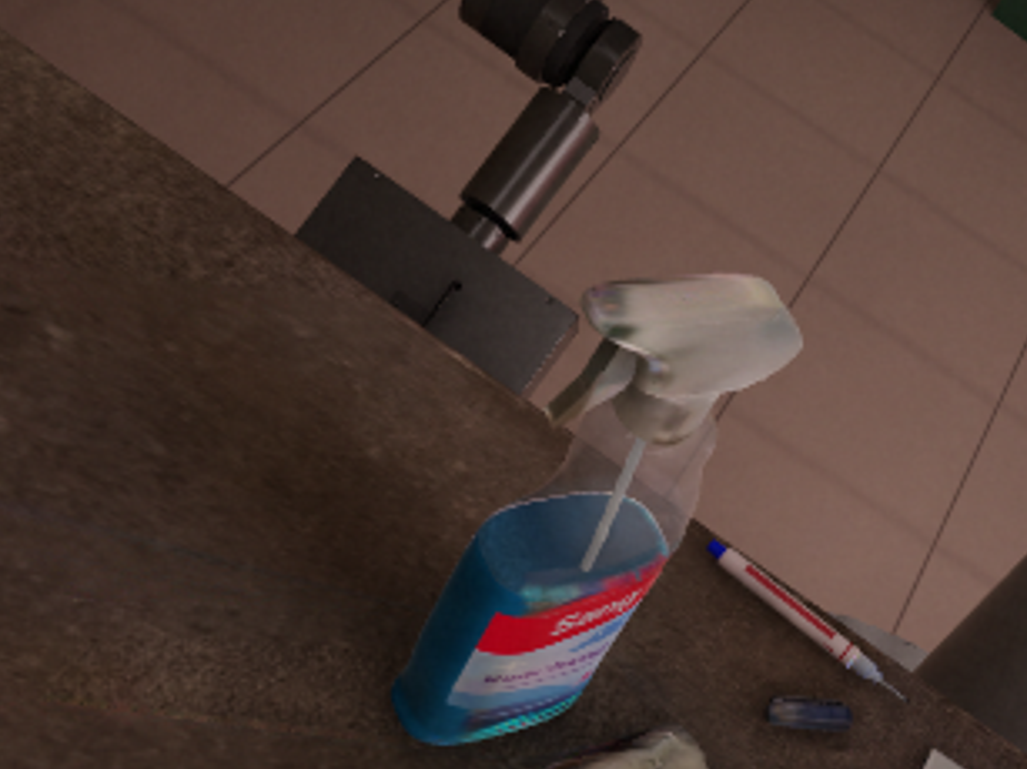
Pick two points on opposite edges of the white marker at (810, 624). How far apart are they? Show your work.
True span: about 12.5 cm
Edge pixels: (709, 543), (907, 702)
Span in the image = sqrt((907 - 709)^2 + (702 - 543)^2) = 254 px
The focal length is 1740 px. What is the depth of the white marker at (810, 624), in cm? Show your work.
Distance from the camera = focal length * true span / span in the image = 1740 * 12.5 / 254 = 85.6 cm
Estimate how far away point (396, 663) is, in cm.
75.6
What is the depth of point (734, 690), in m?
0.825
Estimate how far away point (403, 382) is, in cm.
84.9
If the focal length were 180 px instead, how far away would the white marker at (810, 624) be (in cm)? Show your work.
Distance from the camera = focal length * true span / span in the image = 180 * 12.5 / 254 = 8.9 cm
